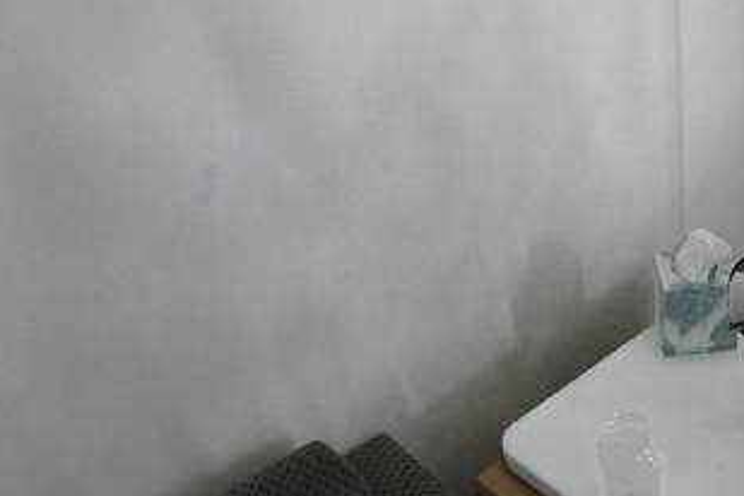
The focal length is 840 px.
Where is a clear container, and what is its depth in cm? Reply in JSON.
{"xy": [622, 465], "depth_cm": 96.7}
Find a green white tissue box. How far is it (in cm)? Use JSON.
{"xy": [704, 323], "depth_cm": 129.5}
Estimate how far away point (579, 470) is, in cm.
116.3
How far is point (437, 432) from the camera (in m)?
1.460
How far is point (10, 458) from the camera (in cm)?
98.6
